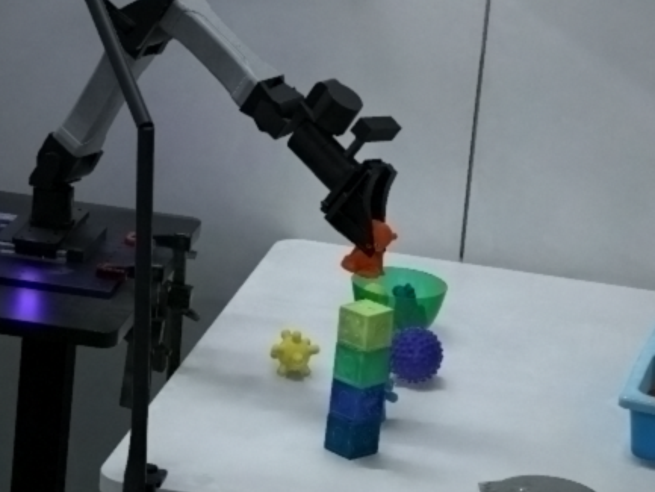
Input: Find the distance between the light green block at (x=359, y=320) and the camera. In m, please. A rough figure will do. Digits only.
Output: 4.2
Input: Find the distance between the orange toy at (x=359, y=267) and the camera. In m, please. A rough figure will do. Digits only.
Output: 4.3
Input: Find the distance between the purple ball at (x=418, y=365) and the camera. In m, please. A rough figure will do. Digits only.
Output: 4.5
Input: Find the distance between point (x=21, y=32) and the camera. In m, please. A rough figure will do. Digits only.
Output: 5.2
Input: Find the distance between point (x=20, y=15) and the camera. In m, please. A rough figure will do. Digits only.
Output: 5.2
Input: Find the distance between point (x=250, y=77) and the camera. In m, please. A rough figure will do. Digits only.
Output: 4.3
